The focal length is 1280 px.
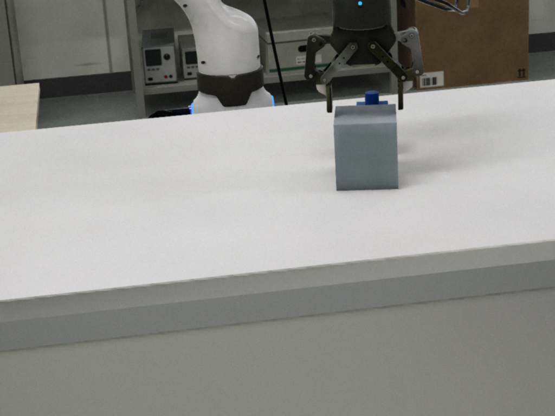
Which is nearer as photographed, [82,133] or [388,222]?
[388,222]

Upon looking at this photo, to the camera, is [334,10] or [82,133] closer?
[334,10]

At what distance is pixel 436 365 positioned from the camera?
2.067 feet

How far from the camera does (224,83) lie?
2208 millimetres

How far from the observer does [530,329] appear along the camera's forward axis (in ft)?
2.07

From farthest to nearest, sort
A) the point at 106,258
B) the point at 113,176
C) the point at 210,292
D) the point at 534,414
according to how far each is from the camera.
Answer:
the point at 113,176 → the point at 106,258 → the point at 534,414 → the point at 210,292

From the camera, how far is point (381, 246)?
1476mm

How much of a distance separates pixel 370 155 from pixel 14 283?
19.30 inches

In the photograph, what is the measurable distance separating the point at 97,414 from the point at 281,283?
0.353ft

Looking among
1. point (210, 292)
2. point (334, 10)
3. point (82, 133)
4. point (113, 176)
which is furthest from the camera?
point (82, 133)

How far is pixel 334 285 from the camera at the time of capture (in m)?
0.60

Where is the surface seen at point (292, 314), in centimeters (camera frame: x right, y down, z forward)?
(0.7, 5.1, 60.6)

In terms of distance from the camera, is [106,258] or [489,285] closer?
[489,285]

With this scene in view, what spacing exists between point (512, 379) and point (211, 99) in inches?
64.26

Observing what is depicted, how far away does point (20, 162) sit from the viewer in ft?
6.13

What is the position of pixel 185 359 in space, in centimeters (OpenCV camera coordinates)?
(-4.4, 7.2, 60.7)

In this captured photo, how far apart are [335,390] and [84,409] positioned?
0.399ft

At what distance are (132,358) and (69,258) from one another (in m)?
0.91

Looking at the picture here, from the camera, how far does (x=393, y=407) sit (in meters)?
0.63

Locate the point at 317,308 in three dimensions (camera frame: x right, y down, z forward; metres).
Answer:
(0.019, 0.048, 0.607)

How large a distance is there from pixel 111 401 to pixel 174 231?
3.133ft

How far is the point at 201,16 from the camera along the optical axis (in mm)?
2174

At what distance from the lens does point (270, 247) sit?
1492mm
